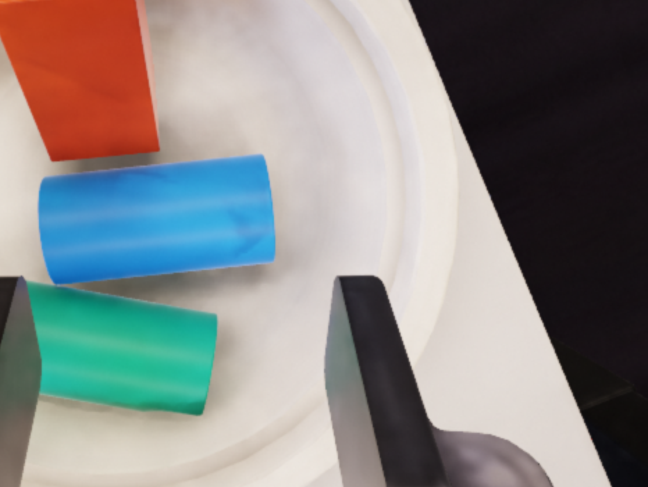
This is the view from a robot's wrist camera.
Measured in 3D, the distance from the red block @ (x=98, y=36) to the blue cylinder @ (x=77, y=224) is 5.0 cm.
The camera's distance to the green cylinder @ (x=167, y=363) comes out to 18.6 cm.
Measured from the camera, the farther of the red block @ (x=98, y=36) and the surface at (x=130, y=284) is the surface at (x=130, y=284).
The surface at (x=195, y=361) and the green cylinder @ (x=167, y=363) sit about 0.7 cm from each other.
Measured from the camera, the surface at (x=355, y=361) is 9.6 cm away.
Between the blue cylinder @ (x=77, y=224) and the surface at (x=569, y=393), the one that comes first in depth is the blue cylinder @ (x=77, y=224).
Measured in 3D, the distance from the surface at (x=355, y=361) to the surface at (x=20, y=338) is 4.5 cm.
